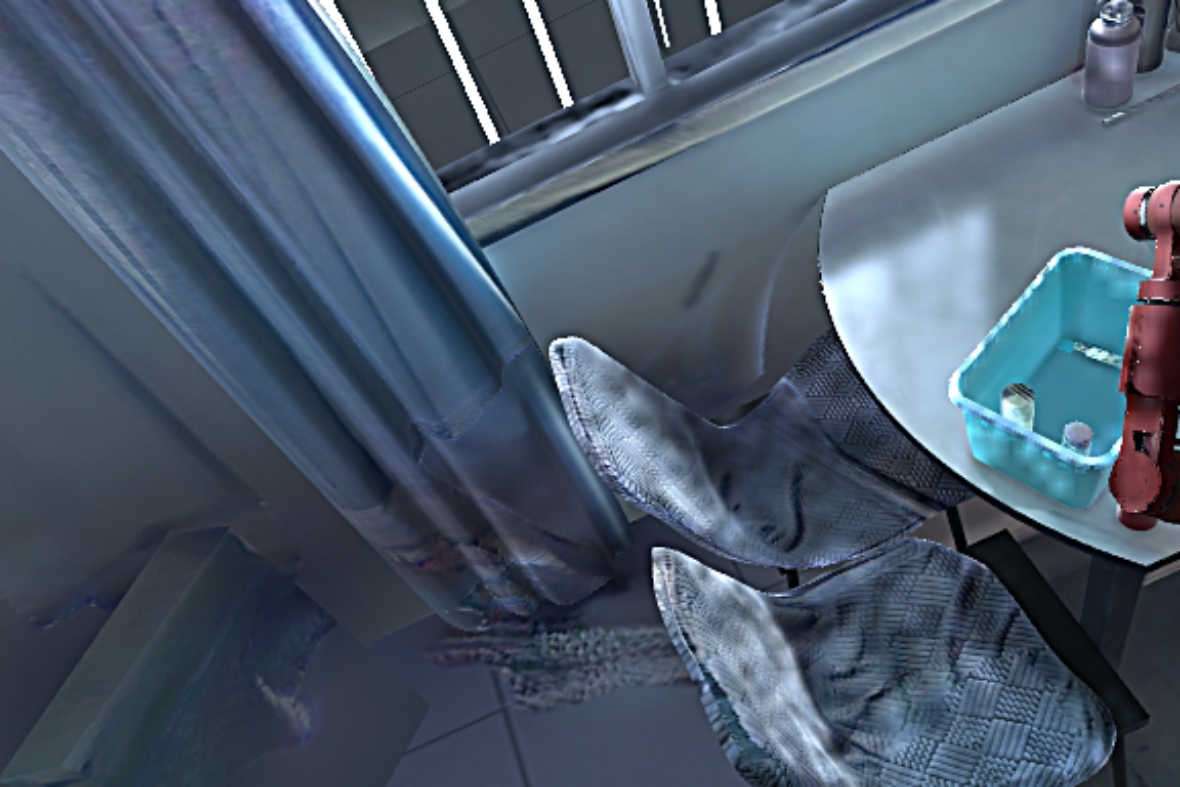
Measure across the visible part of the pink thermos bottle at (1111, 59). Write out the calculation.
Real size ~ 18.7 cm
Opposite edges: (1105, 108), (1119, 0)
Apparent size = sqrt((1119 - 1105)**2 + (108 - 0)**2) = 109 px
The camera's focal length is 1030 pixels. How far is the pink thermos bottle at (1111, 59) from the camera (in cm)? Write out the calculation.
Distance from the camera = focal length * real size / apparent size = 1030 * 18.7 / 109 = 176.7 cm
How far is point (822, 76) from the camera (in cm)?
171.6
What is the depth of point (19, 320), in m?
1.57
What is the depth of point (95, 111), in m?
1.22
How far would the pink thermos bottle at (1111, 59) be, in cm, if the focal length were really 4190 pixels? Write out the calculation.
Distance from the camera = focal length * real size / apparent size = 4190 * 18.7 / 109 = 718.8 cm
